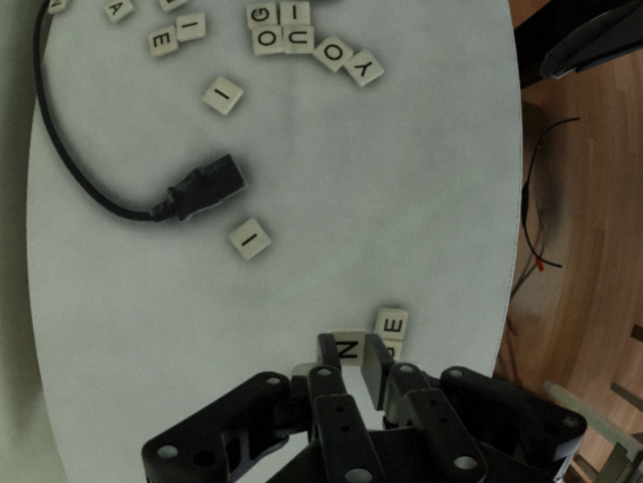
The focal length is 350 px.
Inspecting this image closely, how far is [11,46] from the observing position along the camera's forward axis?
192mm

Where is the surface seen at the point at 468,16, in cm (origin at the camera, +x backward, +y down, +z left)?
(-20.1, -15.9, -11.0)

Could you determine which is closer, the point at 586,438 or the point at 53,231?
the point at 53,231

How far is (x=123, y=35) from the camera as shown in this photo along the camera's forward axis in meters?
0.186

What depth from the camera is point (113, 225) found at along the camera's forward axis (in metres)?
0.200

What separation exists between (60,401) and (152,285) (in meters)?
0.148

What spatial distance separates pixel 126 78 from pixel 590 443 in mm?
1746

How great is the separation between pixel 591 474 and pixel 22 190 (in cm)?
174.6

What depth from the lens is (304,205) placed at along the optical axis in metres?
0.207

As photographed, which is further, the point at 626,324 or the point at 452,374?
the point at 626,324

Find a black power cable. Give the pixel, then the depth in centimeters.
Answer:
(191, 194), 18.5 centimeters

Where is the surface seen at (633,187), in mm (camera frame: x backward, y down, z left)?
(-874, -186, -1092)

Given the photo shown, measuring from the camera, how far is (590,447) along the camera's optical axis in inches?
38.54

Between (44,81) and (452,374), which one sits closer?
(452,374)

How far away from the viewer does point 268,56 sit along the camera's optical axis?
19.6cm

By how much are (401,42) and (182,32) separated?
0.142 metres

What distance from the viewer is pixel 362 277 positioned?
0.214 metres

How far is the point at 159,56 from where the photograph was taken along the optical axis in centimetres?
19.1
